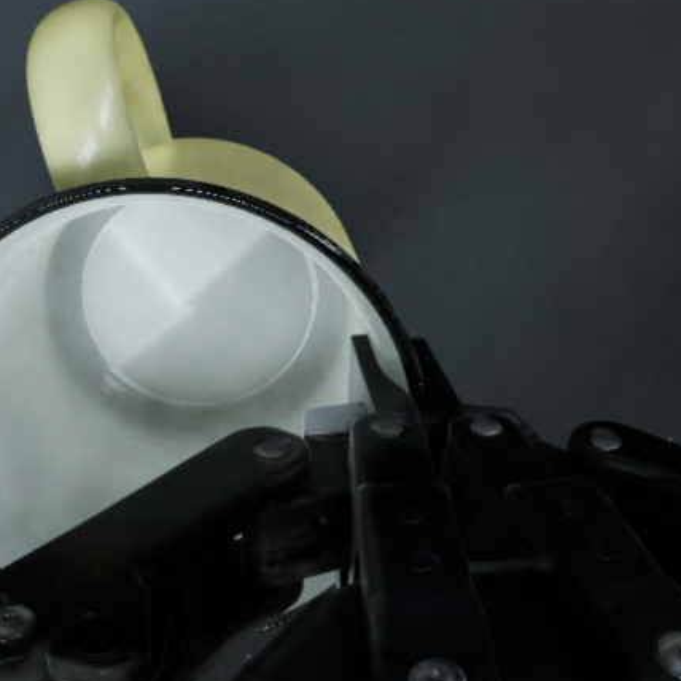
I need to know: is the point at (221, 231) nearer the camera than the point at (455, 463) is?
No.
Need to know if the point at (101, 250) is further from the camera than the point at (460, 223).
No.
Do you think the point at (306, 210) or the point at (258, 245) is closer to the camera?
The point at (306, 210).
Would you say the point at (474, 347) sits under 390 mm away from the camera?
Yes.
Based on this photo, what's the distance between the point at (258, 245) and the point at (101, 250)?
About 41 mm.
